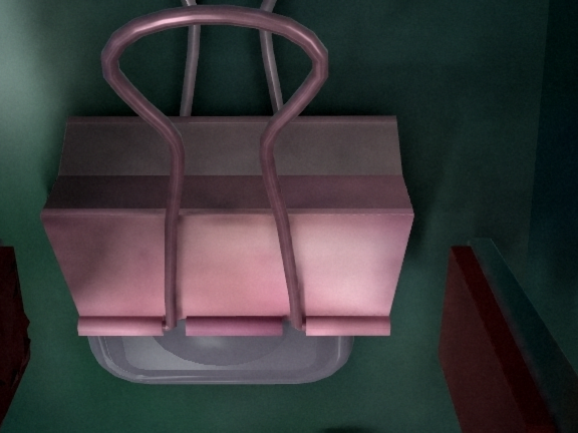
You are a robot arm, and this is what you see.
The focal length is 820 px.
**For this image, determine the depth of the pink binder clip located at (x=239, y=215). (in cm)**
11.3 cm

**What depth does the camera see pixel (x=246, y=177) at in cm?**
12.2 cm

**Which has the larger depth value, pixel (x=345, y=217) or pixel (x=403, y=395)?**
Pixel (x=403, y=395)

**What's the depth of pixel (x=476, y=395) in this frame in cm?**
11.2 cm

